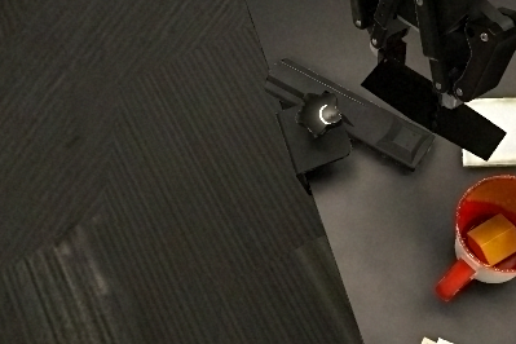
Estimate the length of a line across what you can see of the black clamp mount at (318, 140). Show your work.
Real size ≈ 6.6 cm
Endpoints: (287, 151), (346, 131)
Size in the image = √((346 - 287)² + (151 - 131)²) = 62 px
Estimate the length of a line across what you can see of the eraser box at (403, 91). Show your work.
Real size ≈ 2.8 cm
Endpoints: (393, 108), (416, 72)
Size in the image = √((416 - 393)² + (108 - 72)²) = 43 px
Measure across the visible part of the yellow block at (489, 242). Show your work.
Real size ≈ 4.9 cm
Endpoints: (474, 252), (515, 227)
Size in the image = √((515 - 474)² + (252 - 227)²) = 48 px
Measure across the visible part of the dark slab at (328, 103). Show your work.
Real size ≈ 20.3 cm
Endpoints: (269, 72), (426, 155)
Size in the image = √((426 - 269)² + (155 - 72)²) = 178 px
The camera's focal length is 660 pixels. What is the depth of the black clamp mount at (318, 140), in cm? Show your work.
Depth = focal length · real size / size in the image = 660 · 6.6 / 62 = 70.3 cm
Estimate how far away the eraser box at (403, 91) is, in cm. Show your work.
Depth = focal length · real size / size in the image = 660 · 2.8 / 43 = 43.0 cm
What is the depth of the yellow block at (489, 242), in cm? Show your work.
Depth = focal length · real size / size in the image = 660 · 4.9 / 48 = 67.4 cm
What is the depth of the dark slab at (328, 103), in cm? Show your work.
Depth = focal length · real size / size in the image = 660 · 20.3 / 178 = 75.3 cm
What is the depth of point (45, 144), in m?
1.76
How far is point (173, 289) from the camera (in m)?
1.59
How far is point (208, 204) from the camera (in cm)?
165.0
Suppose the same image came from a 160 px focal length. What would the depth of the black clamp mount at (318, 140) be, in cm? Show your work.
Depth = focal length · real size / size in the image = 160 · 6.6 / 62 = 17.0 cm
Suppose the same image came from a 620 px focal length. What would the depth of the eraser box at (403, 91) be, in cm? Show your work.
Depth = focal length · real size / size in the image = 620 · 2.8 / 43 = 40.4 cm
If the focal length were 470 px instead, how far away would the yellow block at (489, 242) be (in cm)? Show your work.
Depth = focal length · real size / size in the image = 470 · 4.9 / 48 = 48.0 cm
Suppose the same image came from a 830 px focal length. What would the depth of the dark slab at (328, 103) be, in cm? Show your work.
Depth = focal length · real size / size in the image = 830 · 20.3 / 178 = 94.7 cm
